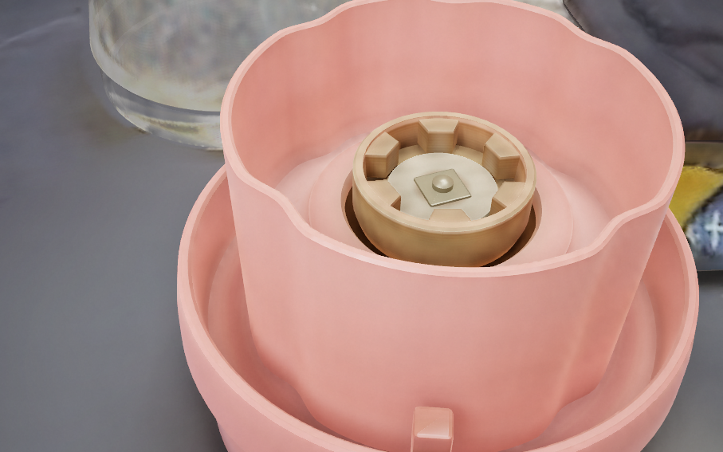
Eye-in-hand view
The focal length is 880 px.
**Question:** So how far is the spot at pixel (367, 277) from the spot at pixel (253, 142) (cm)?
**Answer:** 5.7 centimeters

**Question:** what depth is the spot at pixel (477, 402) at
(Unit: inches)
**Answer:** 6.1 inches

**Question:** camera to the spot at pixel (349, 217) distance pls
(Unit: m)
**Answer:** 0.178 meters

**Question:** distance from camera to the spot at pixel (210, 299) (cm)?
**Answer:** 19.7 centimeters

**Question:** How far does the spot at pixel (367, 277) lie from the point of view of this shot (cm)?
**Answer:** 13.6 centimeters

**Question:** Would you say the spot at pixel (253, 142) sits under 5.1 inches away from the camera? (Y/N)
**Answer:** N

